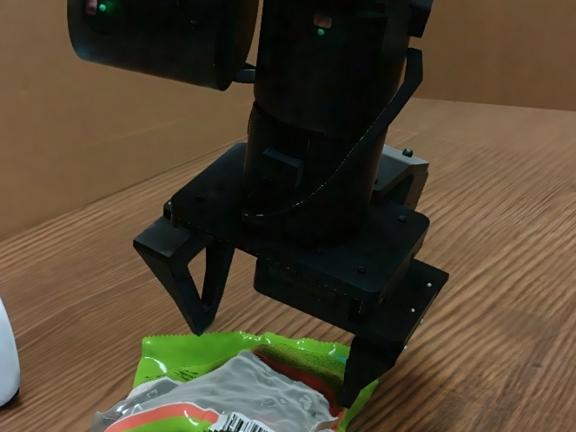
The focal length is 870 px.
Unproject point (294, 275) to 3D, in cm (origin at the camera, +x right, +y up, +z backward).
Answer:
(0.3, -2.5, -36.3)

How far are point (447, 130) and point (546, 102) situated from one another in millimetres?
145

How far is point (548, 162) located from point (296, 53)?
22.66 inches

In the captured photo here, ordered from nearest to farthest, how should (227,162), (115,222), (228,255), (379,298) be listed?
(379,298), (227,162), (228,255), (115,222)

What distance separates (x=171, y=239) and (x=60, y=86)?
0.402 m

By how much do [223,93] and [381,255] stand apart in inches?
24.05

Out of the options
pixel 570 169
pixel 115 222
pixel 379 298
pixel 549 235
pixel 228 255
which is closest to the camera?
pixel 379 298

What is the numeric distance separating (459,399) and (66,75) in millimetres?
466

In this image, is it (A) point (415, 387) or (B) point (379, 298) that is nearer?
(B) point (379, 298)

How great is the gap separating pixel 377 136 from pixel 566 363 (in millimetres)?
245

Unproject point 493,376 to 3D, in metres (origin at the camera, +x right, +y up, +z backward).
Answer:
(0.115, -0.090, -0.484)

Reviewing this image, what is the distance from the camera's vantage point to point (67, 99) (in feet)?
2.512

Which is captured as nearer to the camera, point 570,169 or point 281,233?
point 281,233

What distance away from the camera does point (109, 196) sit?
82.0 cm

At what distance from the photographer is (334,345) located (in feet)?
1.642

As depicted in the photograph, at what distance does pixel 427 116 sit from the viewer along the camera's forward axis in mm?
1024

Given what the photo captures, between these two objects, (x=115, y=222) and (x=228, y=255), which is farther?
(x=115, y=222)

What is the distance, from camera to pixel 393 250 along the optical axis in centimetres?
37.2

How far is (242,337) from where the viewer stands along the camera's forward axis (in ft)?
1.647

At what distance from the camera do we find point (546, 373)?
48.4 centimetres

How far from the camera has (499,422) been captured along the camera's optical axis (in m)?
0.443

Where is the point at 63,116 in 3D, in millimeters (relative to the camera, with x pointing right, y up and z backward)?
(-197, 88, -765)

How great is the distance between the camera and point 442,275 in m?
0.406
